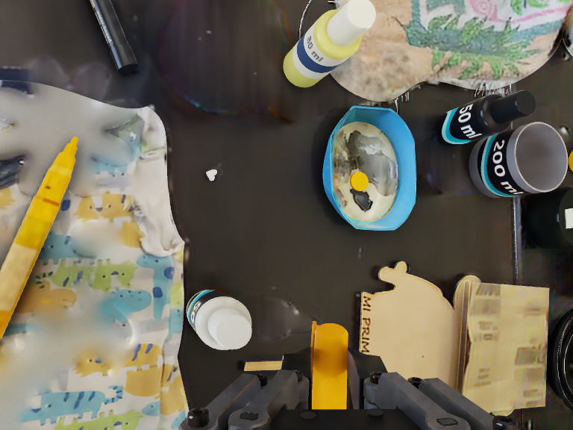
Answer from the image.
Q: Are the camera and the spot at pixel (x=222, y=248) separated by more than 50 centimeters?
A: no
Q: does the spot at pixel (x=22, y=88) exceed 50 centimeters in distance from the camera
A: no
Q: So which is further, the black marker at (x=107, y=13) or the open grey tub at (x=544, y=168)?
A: the open grey tub
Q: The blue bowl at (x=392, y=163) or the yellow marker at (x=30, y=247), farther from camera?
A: the blue bowl
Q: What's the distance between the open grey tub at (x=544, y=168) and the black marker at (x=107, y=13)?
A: about 39.6 centimeters
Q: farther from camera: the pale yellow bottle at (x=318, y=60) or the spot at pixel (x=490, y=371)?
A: the spot at pixel (x=490, y=371)
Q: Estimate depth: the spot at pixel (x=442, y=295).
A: about 39.2 centimeters
